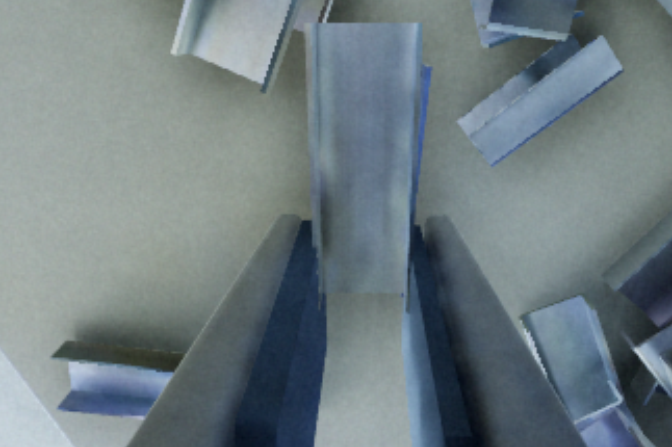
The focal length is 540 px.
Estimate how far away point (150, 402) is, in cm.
11.0
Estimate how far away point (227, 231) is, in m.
0.098
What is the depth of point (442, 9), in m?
0.083
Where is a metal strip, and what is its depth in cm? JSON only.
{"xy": [346, 69], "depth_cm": 6.4}
